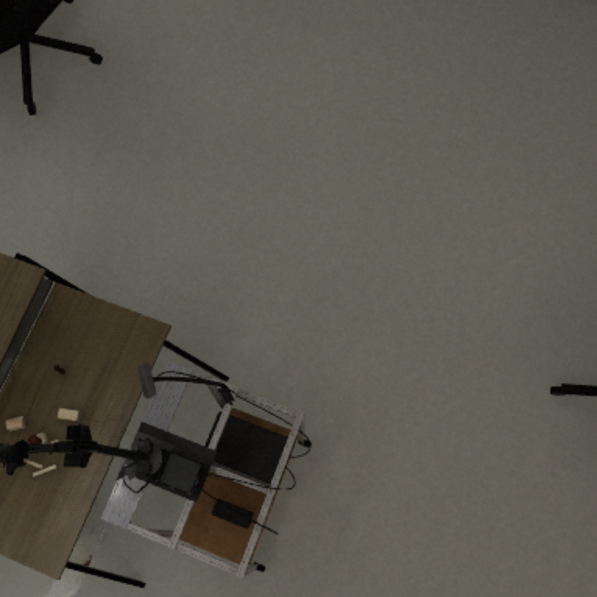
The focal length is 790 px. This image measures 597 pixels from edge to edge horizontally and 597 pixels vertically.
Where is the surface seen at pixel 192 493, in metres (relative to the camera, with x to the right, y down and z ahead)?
(-0.303, 0.555, 2.236)

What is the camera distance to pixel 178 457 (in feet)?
7.35

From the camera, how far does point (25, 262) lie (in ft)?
7.70

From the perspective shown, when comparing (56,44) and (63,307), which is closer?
(63,307)

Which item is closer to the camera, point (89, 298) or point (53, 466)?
point (53, 466)

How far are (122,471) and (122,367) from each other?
313 mm

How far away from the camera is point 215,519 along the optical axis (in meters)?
2.78

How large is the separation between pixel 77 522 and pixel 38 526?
11.4cm

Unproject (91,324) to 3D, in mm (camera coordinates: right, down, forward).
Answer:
(-645, 83, 2425)

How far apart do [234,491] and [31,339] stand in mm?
913

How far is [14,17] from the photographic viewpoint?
3037 millimetres

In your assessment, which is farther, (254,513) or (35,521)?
(254,513)

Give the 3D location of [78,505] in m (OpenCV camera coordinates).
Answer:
(-0.640, 0.603, 2.267)

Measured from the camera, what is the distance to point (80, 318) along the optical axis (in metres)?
2.43

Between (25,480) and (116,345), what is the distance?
476 mm

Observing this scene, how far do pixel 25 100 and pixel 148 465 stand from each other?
1947 millimetres

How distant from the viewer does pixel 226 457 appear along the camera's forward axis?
2.55 meters

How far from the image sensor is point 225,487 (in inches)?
110.85

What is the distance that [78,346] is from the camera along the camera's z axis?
94.70 inches

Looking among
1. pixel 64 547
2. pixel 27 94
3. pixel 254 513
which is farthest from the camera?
pixel 27 94

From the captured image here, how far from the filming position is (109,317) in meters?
2.43

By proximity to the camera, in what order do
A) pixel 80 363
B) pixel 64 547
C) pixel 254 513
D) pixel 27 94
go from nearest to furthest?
pixel 64 547 → pixel 80 363 → pixel 254 513 → pixel 27 94

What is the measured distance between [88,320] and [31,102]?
1.42 meters
